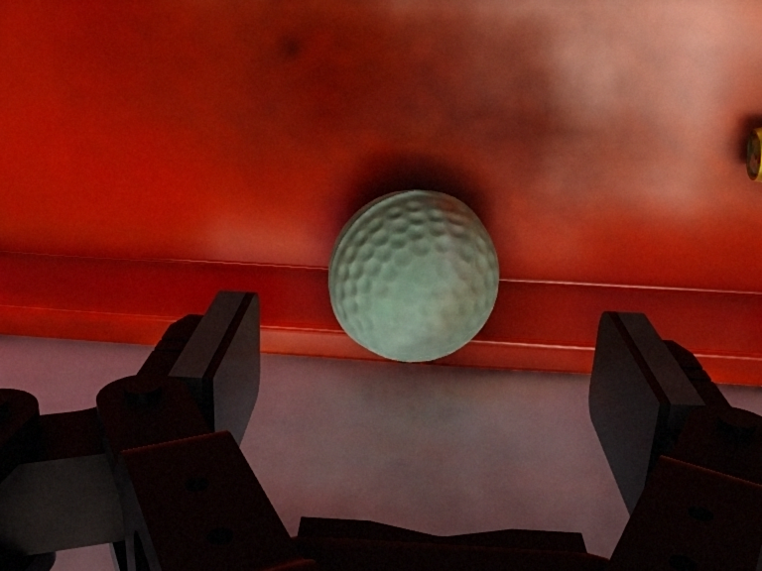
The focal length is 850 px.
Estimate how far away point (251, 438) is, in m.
0.194
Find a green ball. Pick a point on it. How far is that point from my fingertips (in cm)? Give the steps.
Where the fingertips would meet: at (426, 350), depth ~ 15.8 cm
Green ball: at (417, 296), depth ~ 18.1 cm
Forward = object depth - fingertip depth = 18.1 - 15.8 = 2.3 cm
Right of the fingertips ~ -0.1 cm
Down from the fingertips ~ -1.0 cm
Total distance = sqrt(forward**2 + right**2 + down**2) = sqrt(2.3**2 + (-0.1)**2 + (-1.0)**2) = 2.5 cm
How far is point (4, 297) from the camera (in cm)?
22.1
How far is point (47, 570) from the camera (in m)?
0.115
